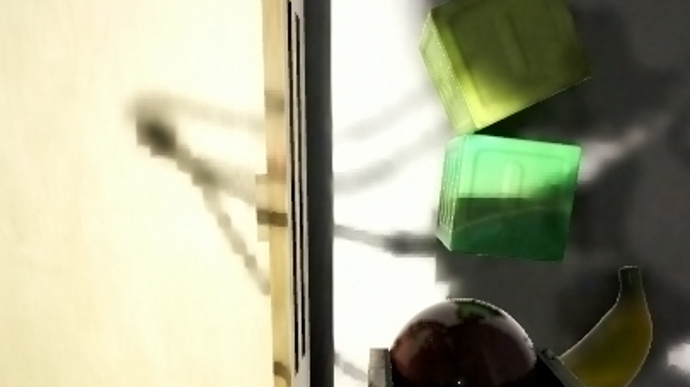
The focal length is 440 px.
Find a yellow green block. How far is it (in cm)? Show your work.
Location: (496, 62)
Endpoints: (432, 79), (570, 14)
Size in pixels = √((570 - 432)² + (79 - 14)²) = 153 px
Real size ≈ 6.8 cm
Distance = focal length × real size / size in pixels = 440 × 6.8 / 153 = 19.6 cm
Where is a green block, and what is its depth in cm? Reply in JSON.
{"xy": [488, 210], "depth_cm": 19.9}
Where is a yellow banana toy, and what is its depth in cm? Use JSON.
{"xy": [617, 355], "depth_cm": 24.1}
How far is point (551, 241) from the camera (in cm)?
20.4
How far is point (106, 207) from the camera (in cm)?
23.2
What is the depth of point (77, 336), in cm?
24.3
